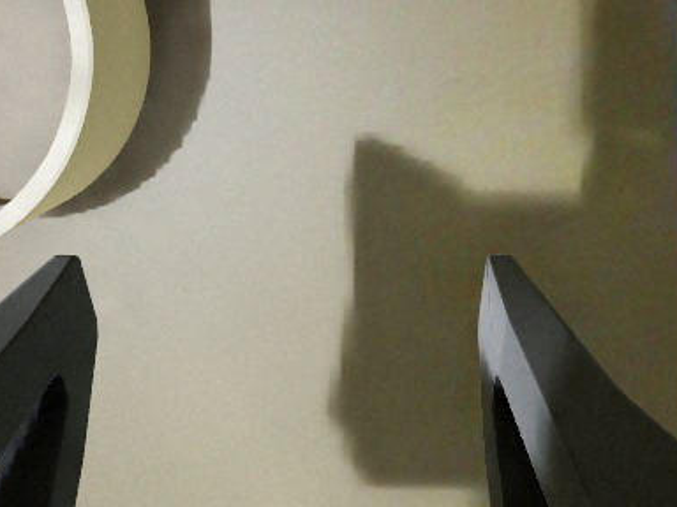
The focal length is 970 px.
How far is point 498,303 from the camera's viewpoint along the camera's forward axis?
0.109 metres

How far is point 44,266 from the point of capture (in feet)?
0.375

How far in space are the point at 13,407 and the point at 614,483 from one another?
5.9cm

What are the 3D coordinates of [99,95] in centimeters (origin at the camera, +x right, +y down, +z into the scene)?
(-4.6, -3.0, 18.5)

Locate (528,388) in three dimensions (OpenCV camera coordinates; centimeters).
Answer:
(1.8, 1.3, 9.3)

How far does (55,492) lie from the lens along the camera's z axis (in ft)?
0.365

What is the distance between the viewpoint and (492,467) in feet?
0.376

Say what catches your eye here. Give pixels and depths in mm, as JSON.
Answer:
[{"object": "beige hollow cylinder", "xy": [104, 64], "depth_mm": 185}]

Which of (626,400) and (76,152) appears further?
(76,152)

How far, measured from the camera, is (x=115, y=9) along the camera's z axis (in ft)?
0.636

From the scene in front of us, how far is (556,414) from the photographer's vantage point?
8.3 cm

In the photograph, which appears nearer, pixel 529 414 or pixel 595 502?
pixel 595 502

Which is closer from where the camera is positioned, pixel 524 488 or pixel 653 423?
pixel 653 423

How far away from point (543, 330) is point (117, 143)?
0.466 feet

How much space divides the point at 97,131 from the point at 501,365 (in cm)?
11.5

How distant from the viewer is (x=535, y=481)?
0.109 m

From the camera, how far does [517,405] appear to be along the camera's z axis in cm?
9.8
